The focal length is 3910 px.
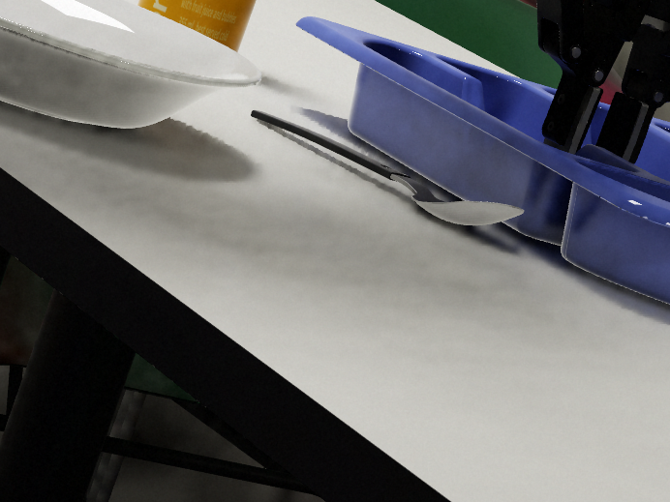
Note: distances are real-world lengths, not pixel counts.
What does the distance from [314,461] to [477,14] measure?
1.665 m

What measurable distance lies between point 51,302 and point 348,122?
317 millimetres

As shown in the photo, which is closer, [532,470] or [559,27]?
[532,470]

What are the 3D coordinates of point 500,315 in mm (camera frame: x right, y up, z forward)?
(65, -26, 1548)

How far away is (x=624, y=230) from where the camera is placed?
173.8 cm

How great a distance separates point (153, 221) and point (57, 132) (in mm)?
144

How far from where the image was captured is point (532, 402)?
54.37 inches

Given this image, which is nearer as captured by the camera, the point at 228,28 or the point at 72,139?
the point at 72,139

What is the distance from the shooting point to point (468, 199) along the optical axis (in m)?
1.834

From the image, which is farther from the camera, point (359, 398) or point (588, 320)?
point (588, 320)

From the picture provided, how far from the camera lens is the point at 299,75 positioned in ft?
6.946

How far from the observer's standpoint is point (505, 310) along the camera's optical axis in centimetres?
156.6

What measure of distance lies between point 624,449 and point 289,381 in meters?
0.150

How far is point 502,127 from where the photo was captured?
1794mm

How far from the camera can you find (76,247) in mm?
1406

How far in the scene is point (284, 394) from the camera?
4.140 feet

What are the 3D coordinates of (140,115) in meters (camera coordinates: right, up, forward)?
(-0.082, 0.057, 1.654)
